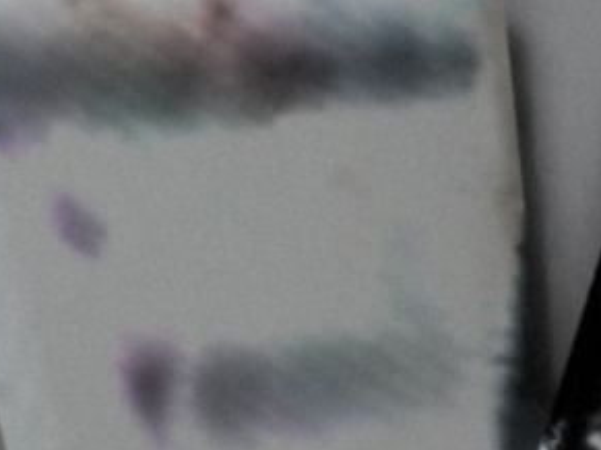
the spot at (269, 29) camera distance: 23.9 inches
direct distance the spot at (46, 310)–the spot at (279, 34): 1.7 inches
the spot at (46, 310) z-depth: 23.4 inches
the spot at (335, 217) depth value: 23.6 inches
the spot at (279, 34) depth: 23.9 inches
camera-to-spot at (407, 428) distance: 23.2 inches
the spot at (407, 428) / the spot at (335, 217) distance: 1.0 inches
